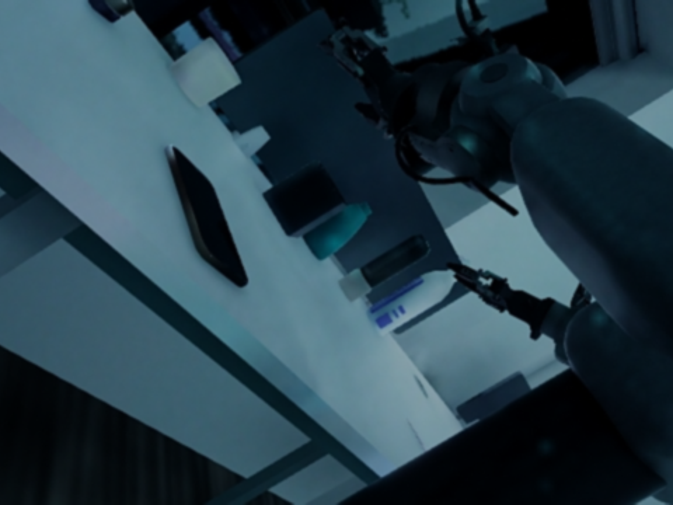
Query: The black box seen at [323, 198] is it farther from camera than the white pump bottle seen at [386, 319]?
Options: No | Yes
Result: No
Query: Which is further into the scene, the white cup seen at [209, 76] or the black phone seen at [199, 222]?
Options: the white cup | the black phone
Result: the white cup
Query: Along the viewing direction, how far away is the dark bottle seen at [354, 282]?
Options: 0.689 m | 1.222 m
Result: 1.222 m
